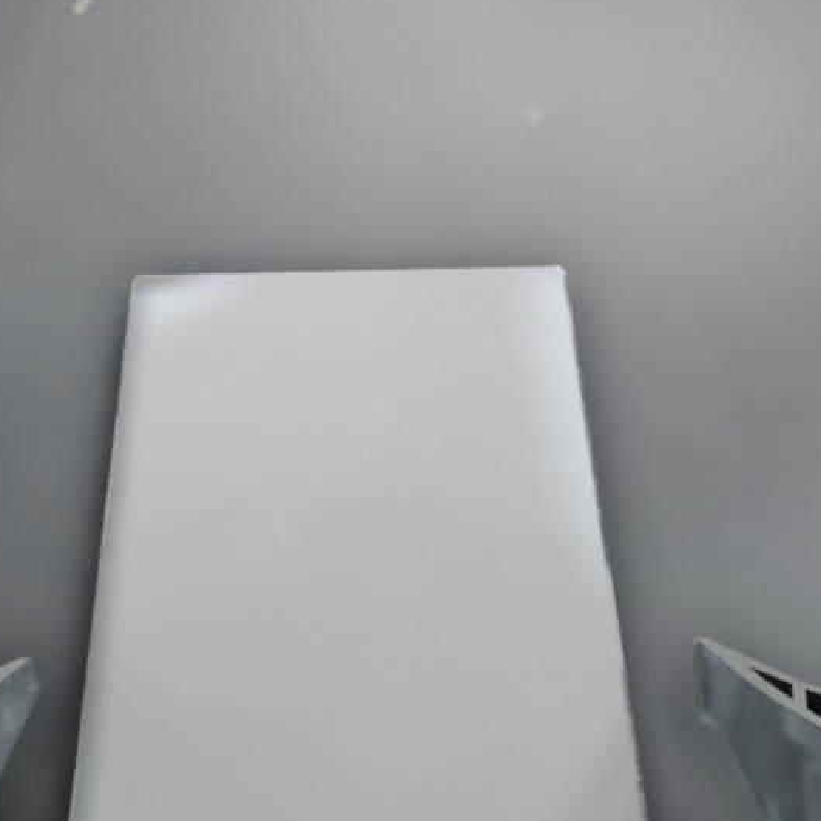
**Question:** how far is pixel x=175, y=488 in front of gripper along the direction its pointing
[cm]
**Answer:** 1.7 cm

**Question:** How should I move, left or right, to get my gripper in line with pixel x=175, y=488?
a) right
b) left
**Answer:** b

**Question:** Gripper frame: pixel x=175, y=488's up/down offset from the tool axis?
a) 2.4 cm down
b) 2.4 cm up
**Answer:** b

